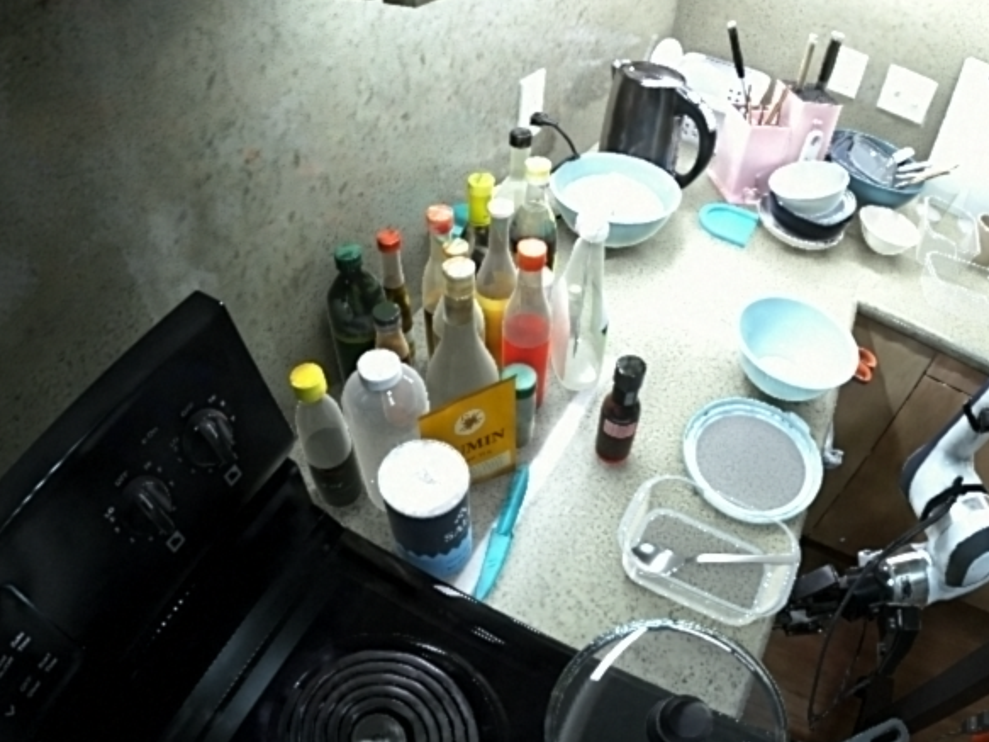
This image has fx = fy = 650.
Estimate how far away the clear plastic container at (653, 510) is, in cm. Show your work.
Physical span ~ 19.7 cm
Edge pixels: (624, 513), (790, 589)
Span in pixels = sqrt((790 - 624)**2 + (589 - 513)**2) = 183 px
Distance = focal length * physical span / span in pixels = 650 * 19.7 / 183 = 70.0 cm
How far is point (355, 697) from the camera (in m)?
0.524
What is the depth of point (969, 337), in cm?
106.8
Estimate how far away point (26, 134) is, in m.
0.292
